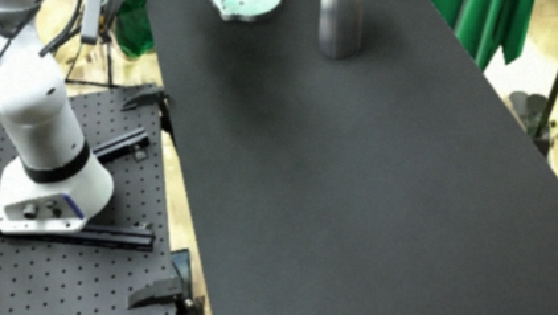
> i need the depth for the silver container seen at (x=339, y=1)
It's about 127.1 cm away.
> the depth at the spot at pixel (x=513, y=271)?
I'd estimate 103.6 cm.
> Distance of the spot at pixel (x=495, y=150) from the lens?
That's 120.5 cm.
